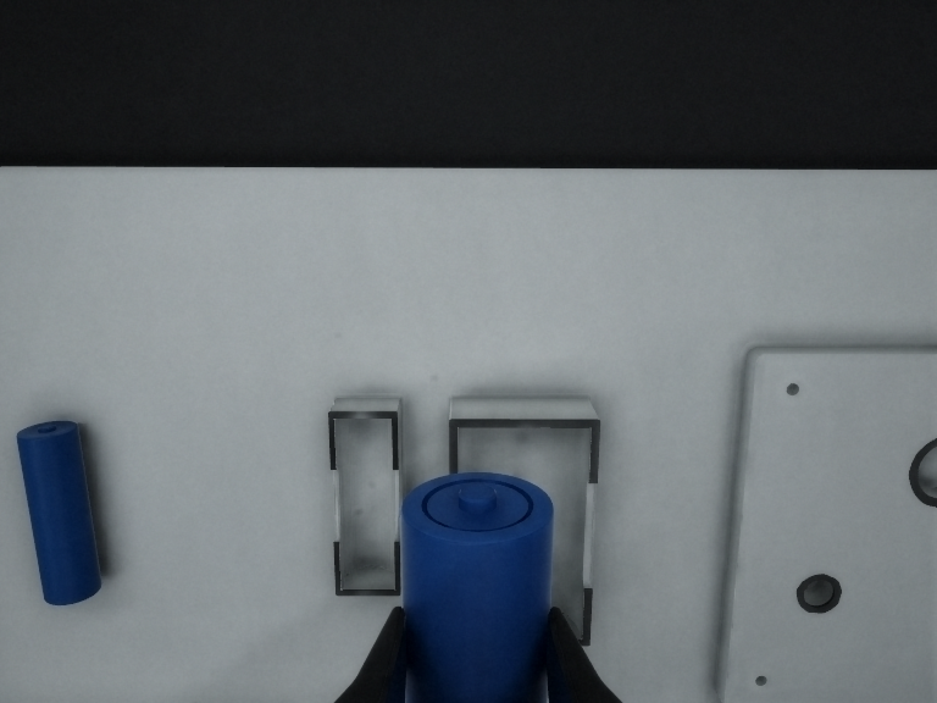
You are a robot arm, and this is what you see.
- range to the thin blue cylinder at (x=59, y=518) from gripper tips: 12.1 cm
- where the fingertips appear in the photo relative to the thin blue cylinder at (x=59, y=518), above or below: below
